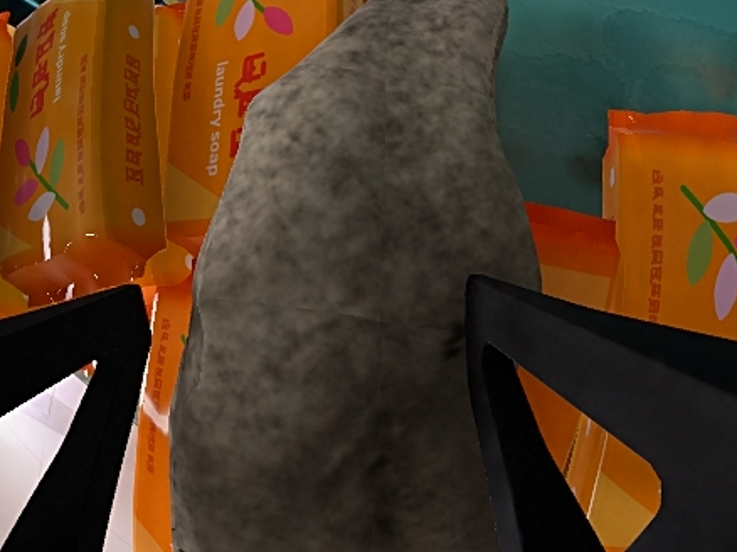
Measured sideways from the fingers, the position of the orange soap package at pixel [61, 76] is 8.3 cm to the left.
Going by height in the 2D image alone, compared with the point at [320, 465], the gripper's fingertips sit higher.
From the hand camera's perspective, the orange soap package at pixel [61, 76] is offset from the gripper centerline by 4.3 cm up.
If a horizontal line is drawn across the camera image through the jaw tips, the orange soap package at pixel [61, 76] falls above it.
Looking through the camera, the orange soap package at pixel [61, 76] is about 13.3 cm away.
